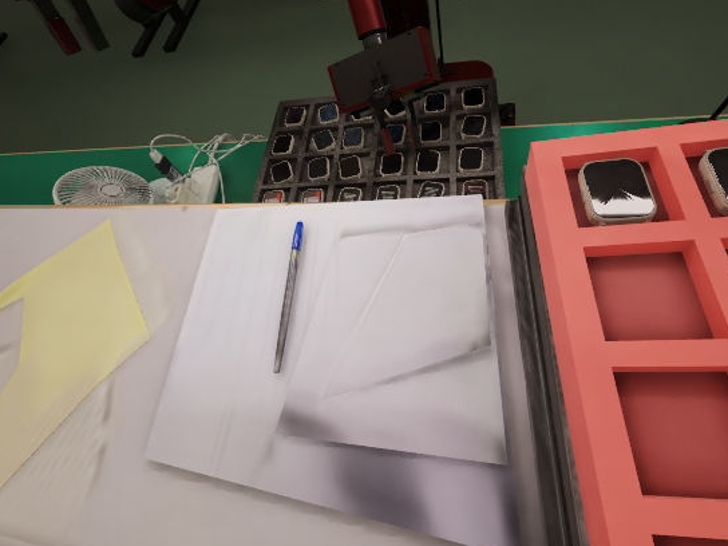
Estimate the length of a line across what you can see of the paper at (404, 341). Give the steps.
Physical size ≈ 18.7 cm
Edges: (390, 449), (420, 226)
Apparent size = √((420 - 390)² + (449 - 226)²) = 225 px
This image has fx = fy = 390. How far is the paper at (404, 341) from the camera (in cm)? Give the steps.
Distance from the camera = focal length × physical size / apparent size = 390 × 18.7 / 225 = 32.4 cm
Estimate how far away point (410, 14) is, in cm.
120.3
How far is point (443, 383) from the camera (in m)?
0.300
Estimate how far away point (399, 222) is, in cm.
38.2
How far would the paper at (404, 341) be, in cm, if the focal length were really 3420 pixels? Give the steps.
Distance from the camera = focal length × physical size / apparent size = 3420 × 18.7 / 225 = 284.2 cm
